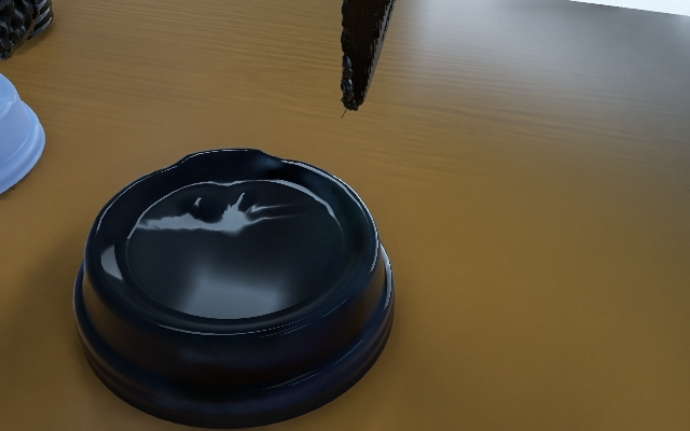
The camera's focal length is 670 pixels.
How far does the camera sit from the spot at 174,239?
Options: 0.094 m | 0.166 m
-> 0.166 m
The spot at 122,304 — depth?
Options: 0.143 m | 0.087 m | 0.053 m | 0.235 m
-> 0.143 m
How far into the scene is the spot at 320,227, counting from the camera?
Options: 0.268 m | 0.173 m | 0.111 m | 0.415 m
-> 0.173 m
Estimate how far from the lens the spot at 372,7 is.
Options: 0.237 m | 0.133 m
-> 0.133 m
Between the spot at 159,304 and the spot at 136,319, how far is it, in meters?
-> 0.009 m
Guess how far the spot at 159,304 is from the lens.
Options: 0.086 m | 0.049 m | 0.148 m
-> 0.148 m
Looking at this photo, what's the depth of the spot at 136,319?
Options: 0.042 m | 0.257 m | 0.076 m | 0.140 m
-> 0.140 m
